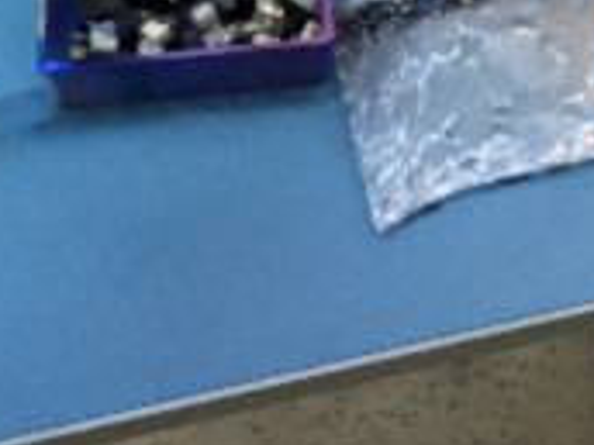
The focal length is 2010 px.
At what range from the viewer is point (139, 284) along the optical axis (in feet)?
5.384

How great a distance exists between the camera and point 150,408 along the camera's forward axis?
156.9cm

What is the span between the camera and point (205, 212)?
167.8 centimetres

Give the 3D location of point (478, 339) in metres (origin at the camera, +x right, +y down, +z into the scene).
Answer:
(0.141, 0.092, 1.571)

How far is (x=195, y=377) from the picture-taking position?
62.13 inches

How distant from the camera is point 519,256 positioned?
1.607 m

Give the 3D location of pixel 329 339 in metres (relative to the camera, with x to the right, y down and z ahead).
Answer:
(0.026, 0.092, 1.583)

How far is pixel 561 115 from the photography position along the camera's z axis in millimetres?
1670

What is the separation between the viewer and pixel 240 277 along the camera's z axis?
163.2cm

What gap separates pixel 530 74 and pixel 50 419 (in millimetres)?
488

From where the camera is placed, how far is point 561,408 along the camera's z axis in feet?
8.036

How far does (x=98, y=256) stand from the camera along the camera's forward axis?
1664 mm

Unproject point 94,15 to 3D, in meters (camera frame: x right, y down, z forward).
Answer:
(-0.177, -0.181, 1.761)
